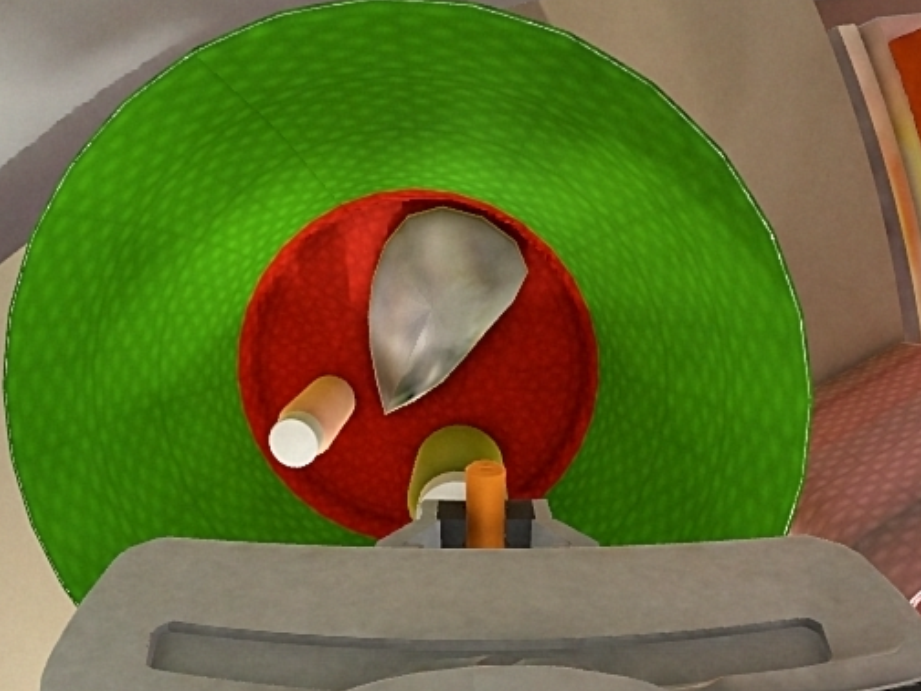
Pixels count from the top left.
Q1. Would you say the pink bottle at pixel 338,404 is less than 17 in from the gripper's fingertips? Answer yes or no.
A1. yes

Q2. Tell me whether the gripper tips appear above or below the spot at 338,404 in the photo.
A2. below

